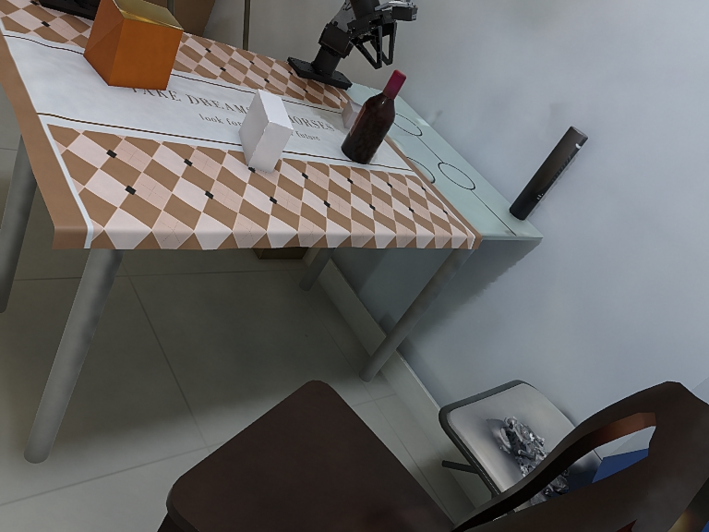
The distance between the lens and the tall white box at (266, 146) is 97.6 centimeters.
Of the pair the orange gold box at (150, 49) and point (470, 489), the one farther out is point (470, 489).
The estimated depth of the dark cylinder at (570, 149) from the camera is 139.6 centimeters.
Relative to point (111, 204), the dark bottle at (372, 114) is further back by 45.3 centimeters.
The camera sees point (381, 449) at a depth of 111.4 centimeters.
Of point (214, 517) and point (344, 233), the more distant from the viewpoint is point (344, 233).
In camera coordinates, point (483, 427) has a depth of 126.5 centimeters.
